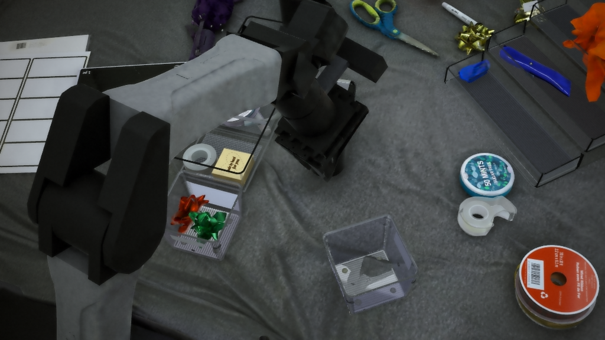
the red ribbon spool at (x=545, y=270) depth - 0.88 m
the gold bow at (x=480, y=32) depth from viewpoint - 1.19 m
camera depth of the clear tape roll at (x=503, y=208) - 0.97 m
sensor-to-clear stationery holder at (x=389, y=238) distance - 0.93 m
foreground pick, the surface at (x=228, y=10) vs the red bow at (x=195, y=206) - the red bow at (x=195, y=206)
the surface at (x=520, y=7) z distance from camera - 1.26 m
